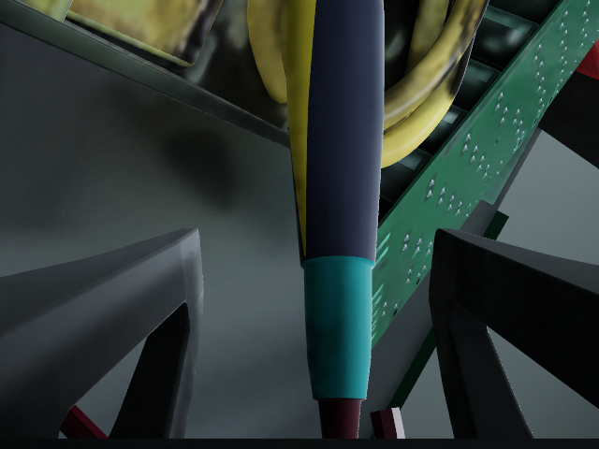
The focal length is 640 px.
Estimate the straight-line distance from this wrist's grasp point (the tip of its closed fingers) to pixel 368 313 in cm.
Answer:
2.5

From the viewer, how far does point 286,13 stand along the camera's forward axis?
0.15 metres

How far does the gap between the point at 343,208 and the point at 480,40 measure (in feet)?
1.16

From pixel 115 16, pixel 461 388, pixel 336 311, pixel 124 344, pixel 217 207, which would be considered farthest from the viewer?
pixel 217 207

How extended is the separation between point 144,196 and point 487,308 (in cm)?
146.4

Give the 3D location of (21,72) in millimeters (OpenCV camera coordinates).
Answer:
(-454, -248, 1050)

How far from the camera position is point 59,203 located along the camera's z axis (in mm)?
1271

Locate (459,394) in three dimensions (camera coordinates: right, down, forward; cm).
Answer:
(2.3, 2.5, 9.5)

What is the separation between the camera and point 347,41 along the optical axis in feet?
0.47

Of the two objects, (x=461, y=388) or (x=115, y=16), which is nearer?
(x=461, y=388)

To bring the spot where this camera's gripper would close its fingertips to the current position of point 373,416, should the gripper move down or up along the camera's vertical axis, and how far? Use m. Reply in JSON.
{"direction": "down", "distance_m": 0.030}

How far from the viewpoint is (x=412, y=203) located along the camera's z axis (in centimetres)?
36.0

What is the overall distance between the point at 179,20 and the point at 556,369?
0.16m

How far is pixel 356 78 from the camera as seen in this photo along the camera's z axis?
0.461ft

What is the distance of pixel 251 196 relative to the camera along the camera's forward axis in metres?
1.94

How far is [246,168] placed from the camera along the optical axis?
1828mm

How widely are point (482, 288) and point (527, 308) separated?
14 millimetres

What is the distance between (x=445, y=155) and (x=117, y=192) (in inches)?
44.86

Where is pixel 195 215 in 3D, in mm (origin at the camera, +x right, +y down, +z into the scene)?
(-279, -24, 1719)

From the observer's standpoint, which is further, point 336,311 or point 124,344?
point 336,311

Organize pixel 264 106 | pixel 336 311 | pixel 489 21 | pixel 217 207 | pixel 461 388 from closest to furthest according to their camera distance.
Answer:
pixel 461 388 → pixel 336 311 → pixel 264 106 → pixel 489 21 → pixel 217 207

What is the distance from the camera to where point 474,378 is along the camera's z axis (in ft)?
0.31

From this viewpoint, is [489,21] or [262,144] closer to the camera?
[489,21]

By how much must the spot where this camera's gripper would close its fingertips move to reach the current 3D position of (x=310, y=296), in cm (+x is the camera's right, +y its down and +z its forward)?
(-0.1, 0.8, 2.0)

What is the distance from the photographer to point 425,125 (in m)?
0.28

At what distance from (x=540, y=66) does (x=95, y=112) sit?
0.95 m

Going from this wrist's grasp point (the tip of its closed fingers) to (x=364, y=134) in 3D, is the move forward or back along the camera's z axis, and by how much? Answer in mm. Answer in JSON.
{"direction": "forward", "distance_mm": 26}
